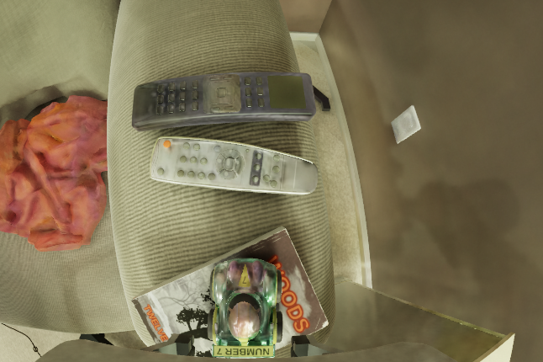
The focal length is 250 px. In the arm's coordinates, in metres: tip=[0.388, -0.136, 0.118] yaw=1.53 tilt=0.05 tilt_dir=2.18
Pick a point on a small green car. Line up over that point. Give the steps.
Small green car: pixel (238, 313)
Spot straight below the gripper: (242, 335)
Gap right in the picture ~ -0.003 m
Gap up in the picture ~ 0.019 m
Picture right, in the arm's axes = (cos(yaw), sin(yaw)) = (cos(1.53), sin(1.53)) = (0.041, 0.999)
Picture up, in the arm's axes = (-sin(yaw), cos(yaw)) = (-0.999, 0.041)
Move = gap right * picture right + gap up * picture up = -0.003 * (0.041, 0.999) + 0.019 * (-0.999, 0.041) = (-0.019, -0.002) m
New position = tip + move = (0.388, -0.136) + (-0.019, -0.002) = (0.369, -0.138) m
Distance to move = sqrt((-0.019)**2 + (-0.002)**2) = 0.019 m
Already lined up (within 0.02 m)? 0.019 < 0.02, so yes
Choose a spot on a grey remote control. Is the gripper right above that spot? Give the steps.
Grey remote control: pixel (213, 166)
Spot straight below the gripper: (242, 335)
Gap right in the picture ~ -0.027 m
Gap up in the picture ~ 0.143 m
Picture right, in the arm's axes = (cos(yaw), sin(yaw)) = (cos(1.53), sin(1.53)) = (0.041, 0.999)
Picture up, in the arm's axes = (-sin(yaw), cos(yaw)) = (-0.999, 0.041)
Move = gap right * picture right + gap up * picture up = -0.027 * (0.041, 0.999) + 0.143 * (-0.999, 0.041) = (-0.144, -0.021) m
New position = tip + move = (0.388, -0.136) + (-0.144, -0.021) = (0.244, -0.157) m
Distance to move = sqrt((-0.144)**2 + (-0.021)**2) = 0.146 m
Lined up (within 0.02 m)? 0.146 >= 0.02, so no
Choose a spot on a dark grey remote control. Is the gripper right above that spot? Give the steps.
Dark grey remote control: pixel (175, 100)
Spot straight below the gripper: (242, 335)
Gap right in the picture ~ -0.069 m
Gap up in the picture ~ 0.213 m
Picture right, in the arm's axes = (cos(yaw), sin(yaw)) = (cos(1.53), sin(1.53)) = (0.041, 0.999)
Picture up, in the arm's axes = (-sin(yaw), cos(yaw)) = (-0.999, 0.041)
Move = gap right * picture right + gap up * picture up = -0.069 * (0.041, 0.999) + 0.213 * (-0.999, 0.041) = (-0.216, -0.060) m
New position = tip + move = (0.388, -0.136) + (-0.216, -0.060) = (0.172, -0.196) m
Distance to move = sqrt((-0.216)**2 + (-0.060)**2) = 0.224 m
Lined up (within 0.02 m)? 0.224 >= 0.02, so no
